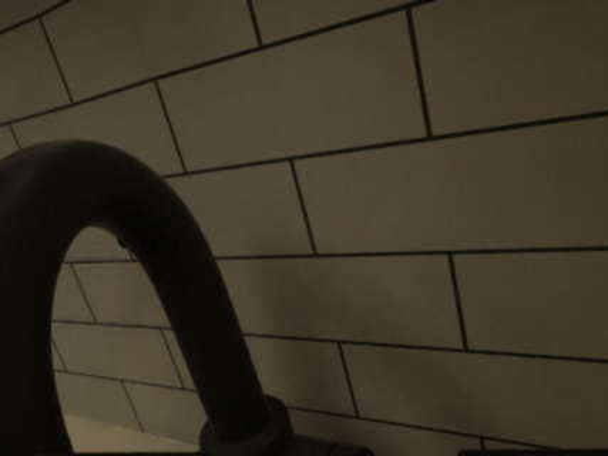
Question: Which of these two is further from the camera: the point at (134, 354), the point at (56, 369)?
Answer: the point at (56, 369)

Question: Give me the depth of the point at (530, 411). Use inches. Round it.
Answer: about 7 inches

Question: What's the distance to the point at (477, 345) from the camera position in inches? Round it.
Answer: about 7 inches

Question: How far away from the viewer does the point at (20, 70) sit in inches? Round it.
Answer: about 9 inches

